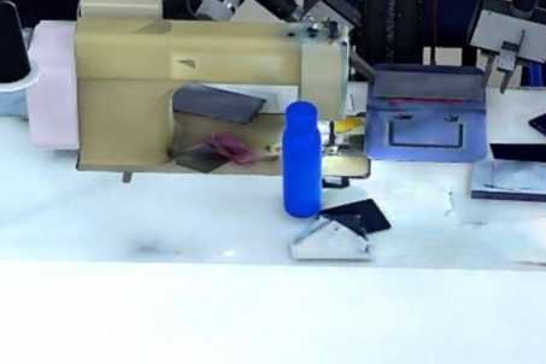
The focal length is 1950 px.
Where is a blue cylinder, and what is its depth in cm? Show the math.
Location: (304, 160)
Opposite edges: (282, 159), (321, 159)
Apparent size = 321 - 282 = 39 px
True size ~ 6.2 cm
Depth = focal length * true size / apparent size = 1950 * 6.2 / 39 = 310.0 cm
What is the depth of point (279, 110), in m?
3.350
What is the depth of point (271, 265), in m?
2.995
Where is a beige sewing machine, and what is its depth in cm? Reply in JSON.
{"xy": [140, 71], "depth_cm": 313.4}
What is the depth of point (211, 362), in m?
2.806
